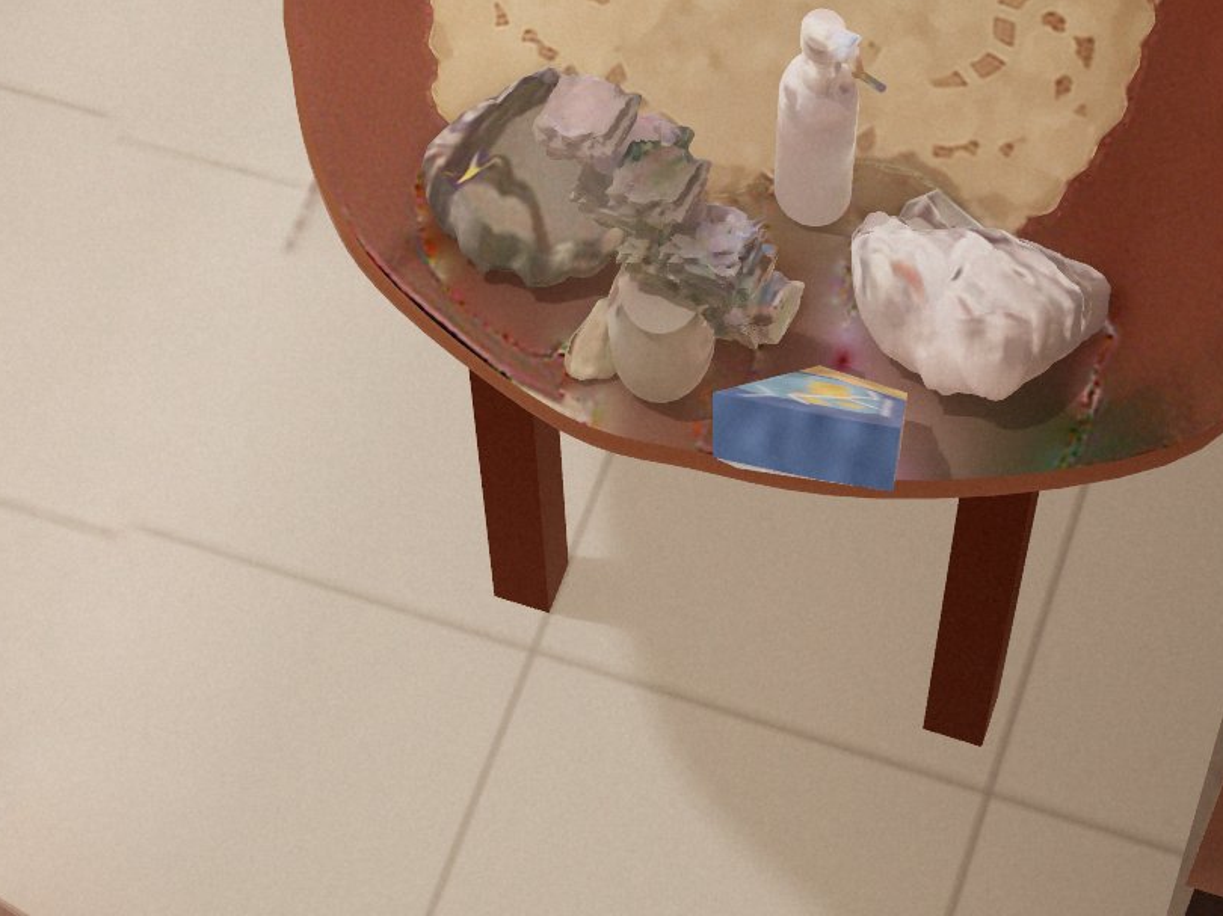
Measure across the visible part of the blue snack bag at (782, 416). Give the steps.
Real span ≈ 10.0 cm
Edge pixels: (712, 406), (902, 435)
Span in the image = √((902 − 712)² + (435 − 406)²) = 192 px
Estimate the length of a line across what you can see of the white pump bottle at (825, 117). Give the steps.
Real span ≈ 4.5 cm
Edge pixels: (777, 115), (857, 119)
Span in the image = √((857 − 777)² + (119 − 115)²) = 80 px
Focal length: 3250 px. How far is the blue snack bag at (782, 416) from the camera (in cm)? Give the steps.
Depth = focal length × real span ÷ span in the image = 3250 × 10.0 ÷ 192 = 169.3 cm
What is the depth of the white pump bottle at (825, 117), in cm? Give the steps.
Depth = focal length × real span ÷ span in the image = 3250 × 4.5 ÷ 80 = 182.8 cm
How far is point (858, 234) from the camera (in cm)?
184.5
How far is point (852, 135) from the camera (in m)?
1.83
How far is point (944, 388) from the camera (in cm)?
180.8
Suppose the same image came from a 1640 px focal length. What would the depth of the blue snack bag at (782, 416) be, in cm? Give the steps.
Depth = focal length × real span ÷ span in the image = 1640 × 10.0 ÷ 192 = 85.4 cm
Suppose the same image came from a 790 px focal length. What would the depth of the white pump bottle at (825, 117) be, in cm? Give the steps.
Depth = focal length × real span ÷ span in the image = 790 × 4.5 ÷ 80 = 44.4 cm
